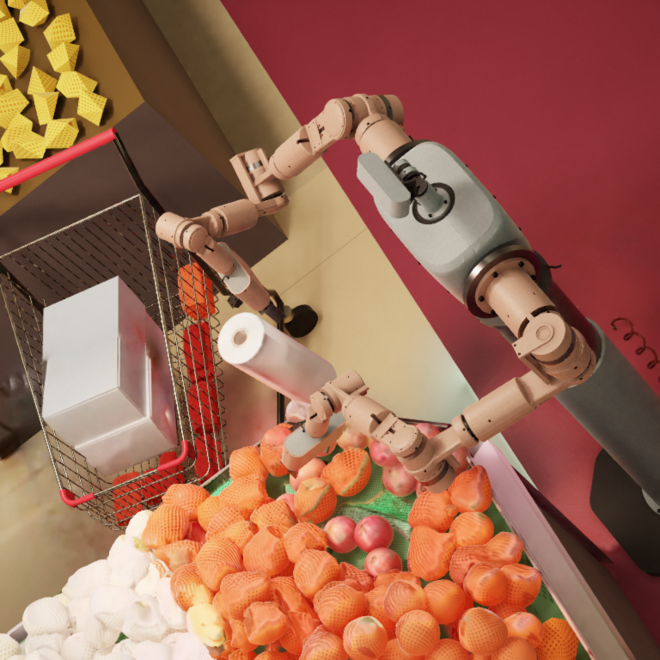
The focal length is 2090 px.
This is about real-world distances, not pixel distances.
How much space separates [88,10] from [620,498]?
1991 mm

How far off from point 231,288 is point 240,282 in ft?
0.075

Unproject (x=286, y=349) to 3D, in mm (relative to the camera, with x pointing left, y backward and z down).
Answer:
(91, -4365, 40)

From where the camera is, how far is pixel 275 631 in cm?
419.7

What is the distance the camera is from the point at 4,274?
549.5 centimetres

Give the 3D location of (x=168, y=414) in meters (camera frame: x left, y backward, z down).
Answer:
(0.419, -5.429, 0.220)

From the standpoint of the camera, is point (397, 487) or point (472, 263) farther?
point (397, 487)

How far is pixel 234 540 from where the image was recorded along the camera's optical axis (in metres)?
4.413

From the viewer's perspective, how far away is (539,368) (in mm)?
3881

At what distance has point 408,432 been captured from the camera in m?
3.954

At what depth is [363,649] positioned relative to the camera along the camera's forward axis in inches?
160.54

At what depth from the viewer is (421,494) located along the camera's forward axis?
432.8cm

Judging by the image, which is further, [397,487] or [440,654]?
[397,487]

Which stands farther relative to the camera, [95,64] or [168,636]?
[95,64]

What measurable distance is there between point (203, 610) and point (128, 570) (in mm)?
276

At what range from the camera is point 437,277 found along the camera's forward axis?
3.988m

